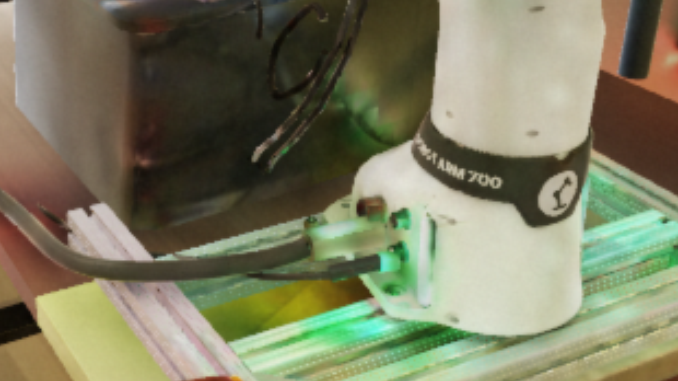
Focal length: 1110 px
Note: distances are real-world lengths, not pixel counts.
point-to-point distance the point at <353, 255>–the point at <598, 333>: 19 cm
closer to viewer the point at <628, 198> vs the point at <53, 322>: the point at <53, 322>
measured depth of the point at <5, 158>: 114 cm
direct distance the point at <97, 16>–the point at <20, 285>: 25 cm
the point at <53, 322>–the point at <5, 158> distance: 30 cm
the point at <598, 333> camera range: 88 cm
